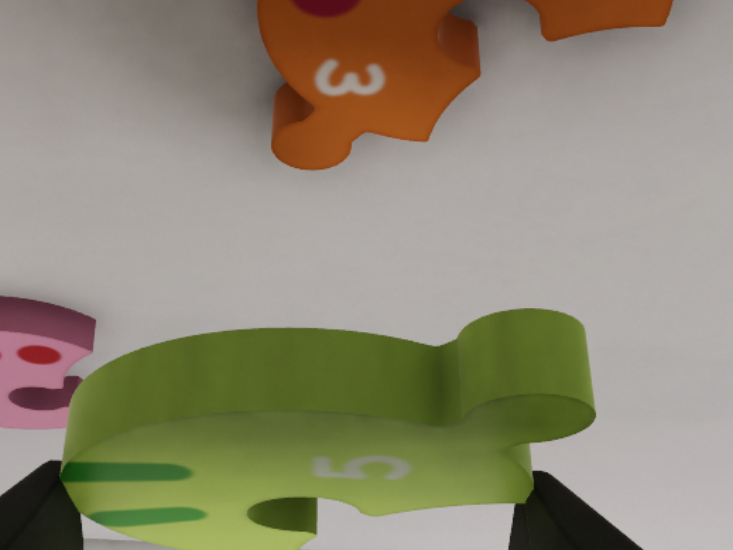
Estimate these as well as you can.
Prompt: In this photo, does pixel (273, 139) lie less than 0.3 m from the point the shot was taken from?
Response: yes

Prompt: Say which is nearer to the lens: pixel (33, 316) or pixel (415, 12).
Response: It looks like pixel (415, 12) is nearer.

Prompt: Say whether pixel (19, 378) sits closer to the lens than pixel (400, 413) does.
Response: no

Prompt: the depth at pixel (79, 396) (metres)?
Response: 0.104 m from the camera.

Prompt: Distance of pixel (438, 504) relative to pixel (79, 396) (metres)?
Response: The distance is about 0.039 m.

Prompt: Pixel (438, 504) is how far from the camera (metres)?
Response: About 0.113 m from the camera.

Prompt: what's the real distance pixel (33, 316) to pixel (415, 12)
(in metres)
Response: 0.109 m or so.

